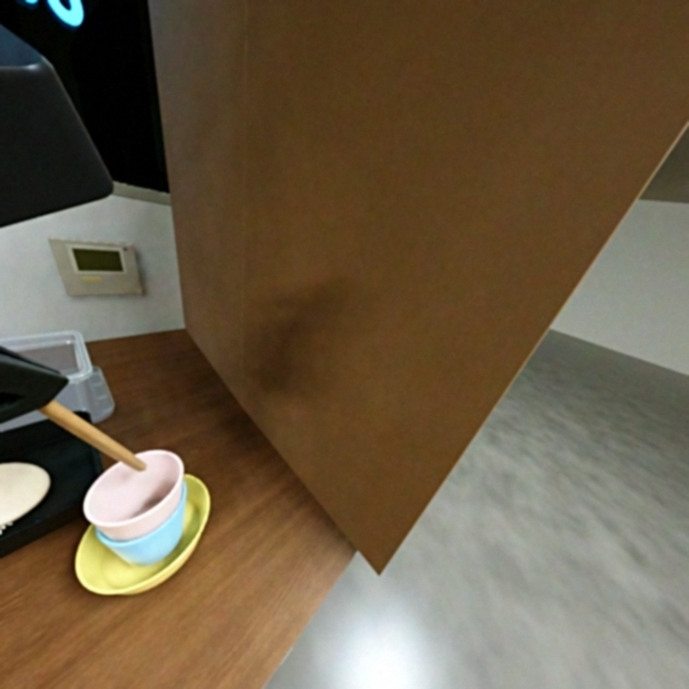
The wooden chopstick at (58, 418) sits 11.7 centimetres from the camera.
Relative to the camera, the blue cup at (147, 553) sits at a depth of 25.0 centimetres.
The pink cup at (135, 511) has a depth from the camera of 27.9 centimetres.
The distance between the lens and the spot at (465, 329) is 17.4 centimetres.
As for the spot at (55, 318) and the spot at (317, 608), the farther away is the spot at (55, 318).
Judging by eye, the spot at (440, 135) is 15.8 centimetres from the camera.
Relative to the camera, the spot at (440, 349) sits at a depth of 18.9 centimetres.
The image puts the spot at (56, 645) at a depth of 21.7 centimetres.
